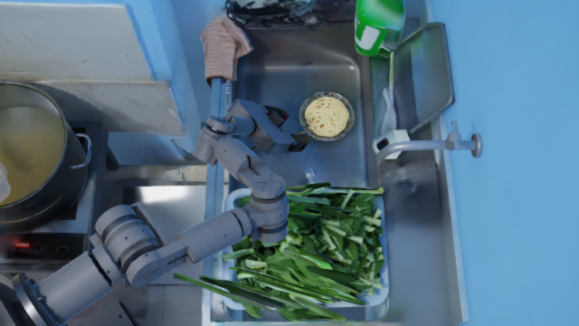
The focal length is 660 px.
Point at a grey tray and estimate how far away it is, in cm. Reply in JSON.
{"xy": [425, 55], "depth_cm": 191.8}
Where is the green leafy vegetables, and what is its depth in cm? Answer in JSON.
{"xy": [332, 244], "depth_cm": 166.5}
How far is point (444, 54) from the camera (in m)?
1.839
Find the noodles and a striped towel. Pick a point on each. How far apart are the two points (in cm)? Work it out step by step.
Noodles: pixel (324, 119), depth ~ 212.3 cm
Striped towel: pixel (221, 40), depth ~ 203.5 cm
Difference across the image ~ 39.9 cm
Depth difference = 212.3 - 203.5 = 8.8 cm
Straight-line distance = sqrt(difference across the image**2 + depth difference**2) = sqrt(39.9**2 + 8.8**2) = 40.9 cm
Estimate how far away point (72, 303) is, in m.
1.272
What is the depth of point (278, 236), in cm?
148.1
